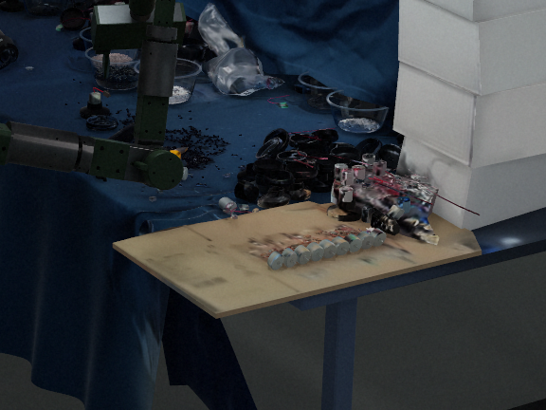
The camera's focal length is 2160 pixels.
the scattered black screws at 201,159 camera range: 13.5 feet.
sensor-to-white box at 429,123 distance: 12.6 feet.
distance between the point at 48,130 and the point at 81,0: 5.4 feet.
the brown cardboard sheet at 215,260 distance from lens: 11.9 feet.
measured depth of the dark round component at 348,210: 12.6 feet.
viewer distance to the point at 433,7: 12.4 feet.
